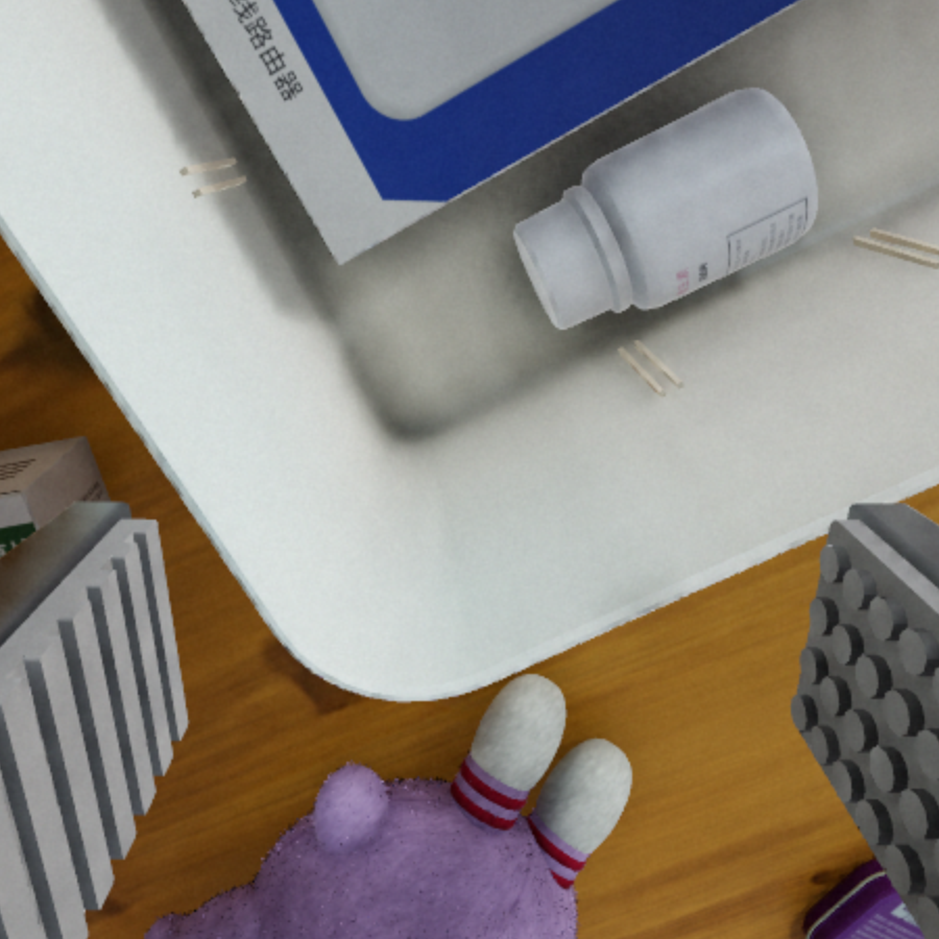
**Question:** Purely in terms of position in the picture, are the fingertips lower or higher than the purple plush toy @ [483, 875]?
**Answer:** higher

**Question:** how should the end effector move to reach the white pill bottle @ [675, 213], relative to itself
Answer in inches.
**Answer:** right: 1.5, then up: 1.2, then forward: 3.4

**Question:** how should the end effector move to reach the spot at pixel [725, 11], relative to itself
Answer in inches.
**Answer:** right: 1.7, then up: 2.5, then forward: 3.4

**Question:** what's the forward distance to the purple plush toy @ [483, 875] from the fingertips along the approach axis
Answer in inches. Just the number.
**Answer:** 3.2

